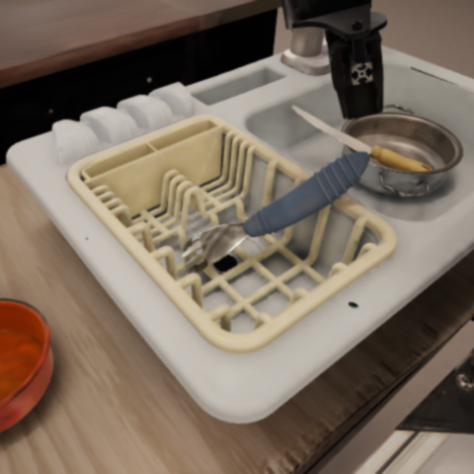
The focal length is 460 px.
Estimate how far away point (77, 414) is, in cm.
27.9
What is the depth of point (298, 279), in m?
0.313
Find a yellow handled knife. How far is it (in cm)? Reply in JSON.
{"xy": [411, 165], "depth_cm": 38.2}
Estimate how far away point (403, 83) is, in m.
0.458
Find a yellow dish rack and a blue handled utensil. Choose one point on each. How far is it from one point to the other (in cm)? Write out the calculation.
Yellow dish rack: pixel (107, 186), depth ≈ 29.9 cm
Blue handled utensil: pixel (259, 223), depth ≈ 29.2 cm
Gap in the image plane ≈ 10.2 cm
Depth gap = 29.9 - 29.2 = 0.7 cm
Total distance = sqrt(gap in the image plane^2 + depth gap^2) = sqrt(10.2^2 + 0.7^2) = 10.2 cm
